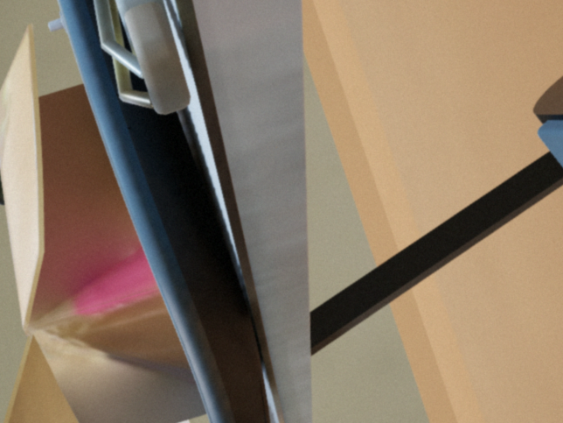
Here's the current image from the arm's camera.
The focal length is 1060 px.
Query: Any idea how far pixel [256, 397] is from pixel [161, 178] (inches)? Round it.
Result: About 3 in.
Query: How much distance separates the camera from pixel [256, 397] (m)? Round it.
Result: Roughly 0.30 m from the viewpoint.
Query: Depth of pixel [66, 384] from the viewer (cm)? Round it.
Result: The depth is 62 cm.
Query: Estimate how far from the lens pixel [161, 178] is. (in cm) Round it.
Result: Its depth is about 27 cm.
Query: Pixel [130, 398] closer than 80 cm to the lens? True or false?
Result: True
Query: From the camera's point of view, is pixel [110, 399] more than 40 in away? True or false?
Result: False
